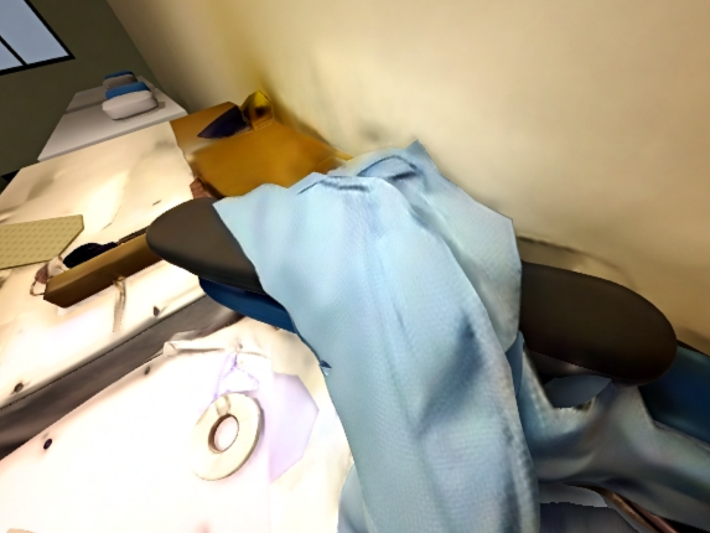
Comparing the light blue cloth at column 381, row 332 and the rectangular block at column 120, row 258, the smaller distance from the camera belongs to the light blue cloth.
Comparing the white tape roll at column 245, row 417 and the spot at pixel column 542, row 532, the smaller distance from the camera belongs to the spot at pixel column 542, row 532.
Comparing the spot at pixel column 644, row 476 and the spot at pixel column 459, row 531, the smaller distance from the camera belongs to the spot at pixel column 459, row 531.
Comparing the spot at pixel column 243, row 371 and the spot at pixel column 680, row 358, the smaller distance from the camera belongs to the spot at pixel column 680, row 358.
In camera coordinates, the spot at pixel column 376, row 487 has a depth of 5.6 in.
